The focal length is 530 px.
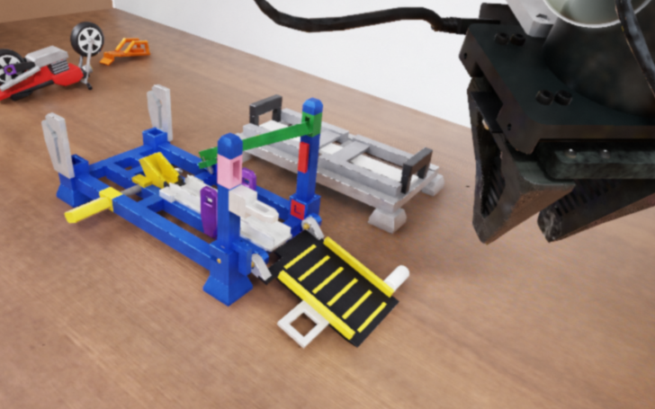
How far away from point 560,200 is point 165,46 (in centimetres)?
84.6

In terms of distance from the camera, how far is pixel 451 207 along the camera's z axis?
1.859 ft

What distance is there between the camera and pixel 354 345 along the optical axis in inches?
15.05

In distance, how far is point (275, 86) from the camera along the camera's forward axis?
0.827 m

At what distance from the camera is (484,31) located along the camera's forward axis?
0.686 ft

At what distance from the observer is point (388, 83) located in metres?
0.815

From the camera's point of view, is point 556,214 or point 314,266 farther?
point 314,266

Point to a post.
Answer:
[243, 200]

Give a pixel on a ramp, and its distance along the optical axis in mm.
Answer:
(361, 306), 410 mm

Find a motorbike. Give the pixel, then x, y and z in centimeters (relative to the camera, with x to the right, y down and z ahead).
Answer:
(10, 79), at (-40.5, -16.0, 66.8)

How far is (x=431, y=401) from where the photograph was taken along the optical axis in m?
0.350

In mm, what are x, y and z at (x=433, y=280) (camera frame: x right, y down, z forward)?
(92, 66, 457)

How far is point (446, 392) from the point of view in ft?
1.173

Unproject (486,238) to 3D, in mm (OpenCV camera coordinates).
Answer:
(77, 17, 256)

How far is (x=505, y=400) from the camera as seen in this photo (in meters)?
0.357

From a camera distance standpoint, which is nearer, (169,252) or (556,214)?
(556,214)

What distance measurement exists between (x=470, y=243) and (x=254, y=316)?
230 millimetres

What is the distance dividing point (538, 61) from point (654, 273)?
39.9 centimetres

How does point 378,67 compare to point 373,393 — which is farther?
point 378,67

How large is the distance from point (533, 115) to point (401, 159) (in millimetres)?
406
